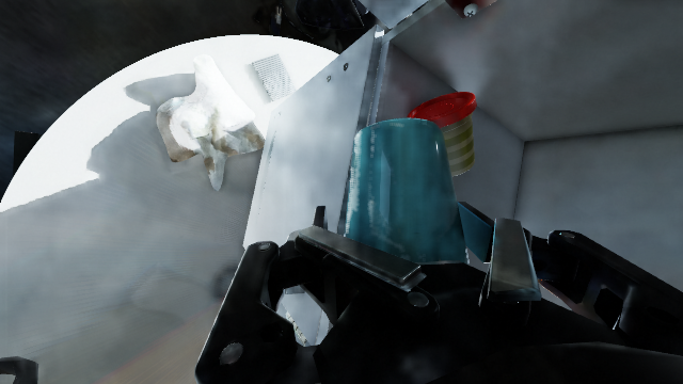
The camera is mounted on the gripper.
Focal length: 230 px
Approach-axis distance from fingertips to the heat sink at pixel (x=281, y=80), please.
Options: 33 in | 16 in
16 in
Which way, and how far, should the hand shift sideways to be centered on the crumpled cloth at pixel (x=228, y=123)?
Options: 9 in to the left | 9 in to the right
9 in to the left
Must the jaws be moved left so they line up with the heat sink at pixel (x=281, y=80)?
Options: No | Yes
Yes
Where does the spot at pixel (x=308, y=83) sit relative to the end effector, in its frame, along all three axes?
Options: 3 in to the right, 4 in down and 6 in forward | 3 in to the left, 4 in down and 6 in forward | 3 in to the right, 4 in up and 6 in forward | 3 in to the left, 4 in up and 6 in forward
3 in to the left, 4 in up and 6 in forward
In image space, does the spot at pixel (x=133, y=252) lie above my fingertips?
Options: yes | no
no
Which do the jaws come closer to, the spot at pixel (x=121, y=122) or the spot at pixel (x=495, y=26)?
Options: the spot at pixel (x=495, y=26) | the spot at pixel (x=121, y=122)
the spot at pixel (x=495, y=26)
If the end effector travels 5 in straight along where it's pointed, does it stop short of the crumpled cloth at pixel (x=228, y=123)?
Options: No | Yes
Yes
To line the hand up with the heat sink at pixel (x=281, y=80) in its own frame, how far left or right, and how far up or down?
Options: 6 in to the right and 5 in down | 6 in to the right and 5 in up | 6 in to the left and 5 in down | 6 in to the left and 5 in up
6 in to the left and 5 in up
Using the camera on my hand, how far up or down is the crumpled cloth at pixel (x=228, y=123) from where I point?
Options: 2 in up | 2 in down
2 in up
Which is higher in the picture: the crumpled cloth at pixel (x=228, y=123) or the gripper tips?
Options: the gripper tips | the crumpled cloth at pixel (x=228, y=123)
the crumpled cloth at pixel (x=228, y=123)
